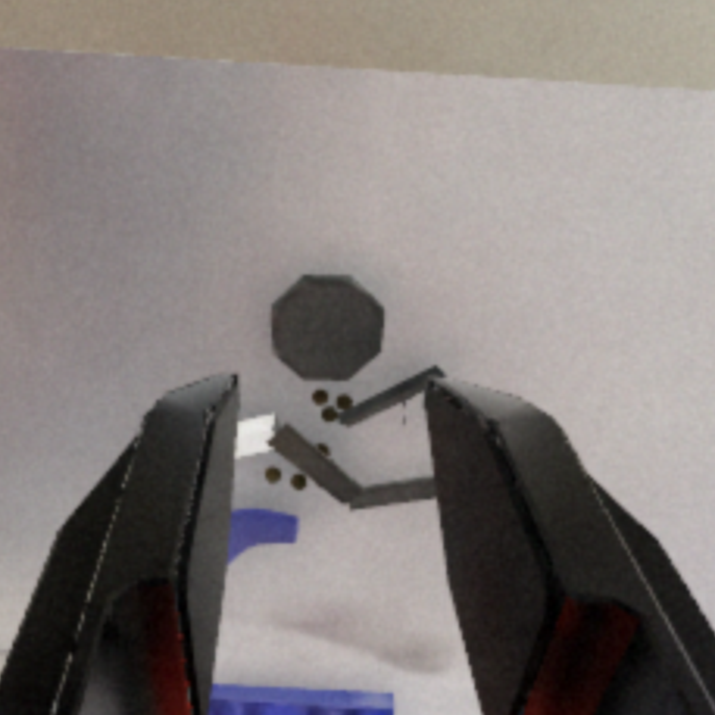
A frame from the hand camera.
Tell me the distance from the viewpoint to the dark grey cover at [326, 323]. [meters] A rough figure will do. It's about 0.12 m away.
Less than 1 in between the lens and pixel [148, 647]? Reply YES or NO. NO
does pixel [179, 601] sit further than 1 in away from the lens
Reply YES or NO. YES
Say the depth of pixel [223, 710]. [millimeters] Depth: 184 mm.
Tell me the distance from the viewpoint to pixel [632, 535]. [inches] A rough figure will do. About 3 in.
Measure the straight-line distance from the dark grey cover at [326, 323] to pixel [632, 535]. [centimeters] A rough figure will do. They're about 7 cm apart.
